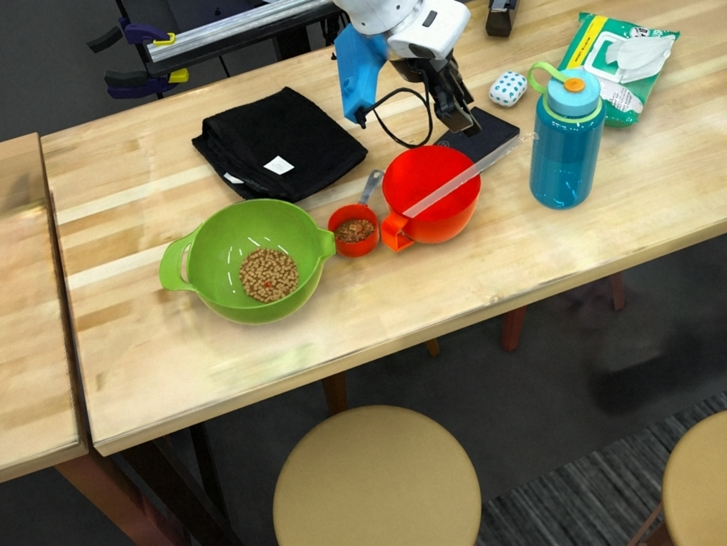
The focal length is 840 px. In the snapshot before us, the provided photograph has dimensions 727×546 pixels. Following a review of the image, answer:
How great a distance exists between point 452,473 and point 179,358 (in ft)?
1.614

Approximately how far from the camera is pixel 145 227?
1.309 metres

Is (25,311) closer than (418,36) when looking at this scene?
No

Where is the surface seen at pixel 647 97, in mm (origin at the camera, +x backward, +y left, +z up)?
(-1309, -441, 272)

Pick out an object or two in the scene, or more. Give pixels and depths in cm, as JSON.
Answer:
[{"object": "wet wipe", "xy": [646, 48], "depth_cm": 130.8}, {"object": "folded black cloth", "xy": [263, 162], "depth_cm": 131.7}, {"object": "red measuring cup", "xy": [339, 215], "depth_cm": 125.1}, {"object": "green bowl", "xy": [271, 229], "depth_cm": 123.5}, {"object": "blue water bottle", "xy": [559, 155], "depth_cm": 114.0}, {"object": "long clear plastic strip", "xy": [493, 157], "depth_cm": 116.9}]

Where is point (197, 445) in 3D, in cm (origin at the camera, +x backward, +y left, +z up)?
(-181.4, 35.7, -37.0)

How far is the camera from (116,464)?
1322mm

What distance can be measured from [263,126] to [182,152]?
149 mm

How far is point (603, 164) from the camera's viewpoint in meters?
1.287

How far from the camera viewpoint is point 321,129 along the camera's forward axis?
1.343m

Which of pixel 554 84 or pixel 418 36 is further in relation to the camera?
pixel 554 84

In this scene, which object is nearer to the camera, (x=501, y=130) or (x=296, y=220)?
(x=296, y=220)

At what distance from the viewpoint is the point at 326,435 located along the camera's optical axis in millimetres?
1430

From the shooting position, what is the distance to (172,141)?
140.6 cm

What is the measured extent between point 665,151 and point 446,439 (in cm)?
57.6

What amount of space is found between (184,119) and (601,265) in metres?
0.729

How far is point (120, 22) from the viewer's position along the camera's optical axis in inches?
69.46

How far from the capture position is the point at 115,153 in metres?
1.404
